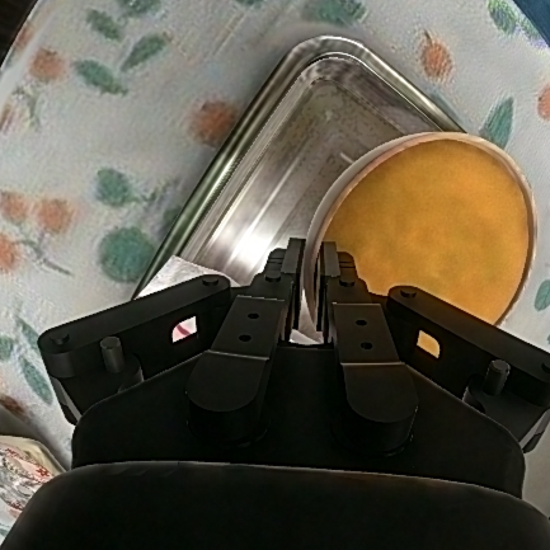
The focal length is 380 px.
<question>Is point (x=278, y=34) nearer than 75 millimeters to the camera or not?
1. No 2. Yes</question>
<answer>1.</answer>
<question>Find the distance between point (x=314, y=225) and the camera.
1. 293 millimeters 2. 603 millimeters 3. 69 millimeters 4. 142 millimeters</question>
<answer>4.</answer>
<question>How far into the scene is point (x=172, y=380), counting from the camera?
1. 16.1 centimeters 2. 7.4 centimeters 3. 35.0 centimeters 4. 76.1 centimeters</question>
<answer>2.</answer>
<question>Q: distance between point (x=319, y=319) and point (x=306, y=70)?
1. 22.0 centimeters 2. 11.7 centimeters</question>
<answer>2.</answer>
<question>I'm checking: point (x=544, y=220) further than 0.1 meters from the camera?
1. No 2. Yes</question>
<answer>2.</answer>
